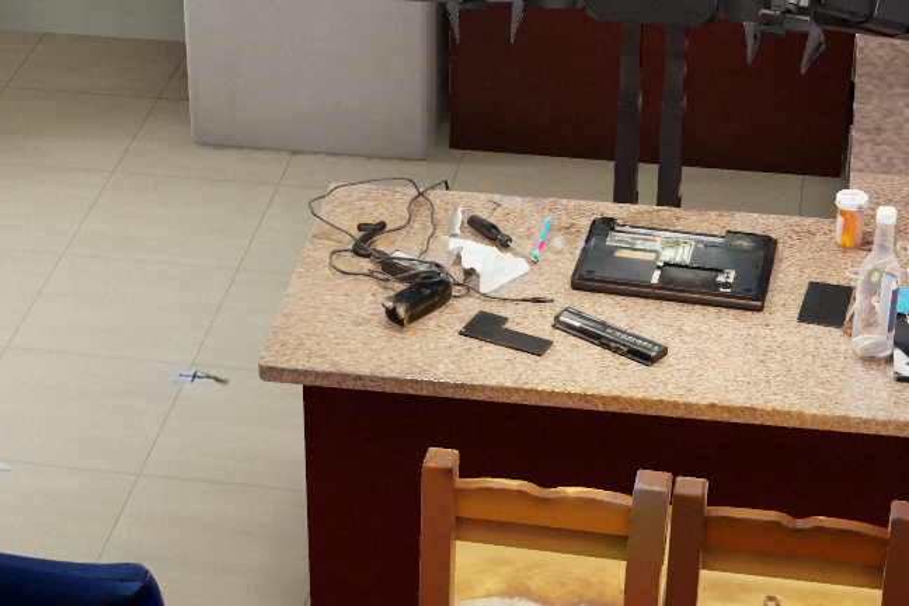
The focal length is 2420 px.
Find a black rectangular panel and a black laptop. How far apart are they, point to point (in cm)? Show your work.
Black rectangular panel: at (832, 296), depth ≈ 429.7 cm
Black laptop: at (617, 267), depth ≈ 434.3 cm
Difference in the image plane ≈ 38.0 cm
Depth difference = 434.3 − 429.7 = 4.6 cm
Total distance = √(difference in the image plane² + depth difference²) = √(38.0² + 4.6²) = 38.3 cm
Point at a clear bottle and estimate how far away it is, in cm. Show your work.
Location: (878, 299)
Edge pixels: (857, 289), (898, 293)
Size in pixels = √((898 − 857)² + (293 − 289)²) = 41 px
Actual size ≈ 6.8 cm
Distance from the camera = focal length × actual size ÷ size in pixels = 2420 × 6.8 ÷ 41 = 401.4 cm
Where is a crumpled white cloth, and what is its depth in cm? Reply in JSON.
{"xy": [504, 267], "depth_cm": 436.8}
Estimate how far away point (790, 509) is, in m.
4.34
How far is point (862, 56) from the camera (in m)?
5.16
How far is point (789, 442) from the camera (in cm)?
427.3
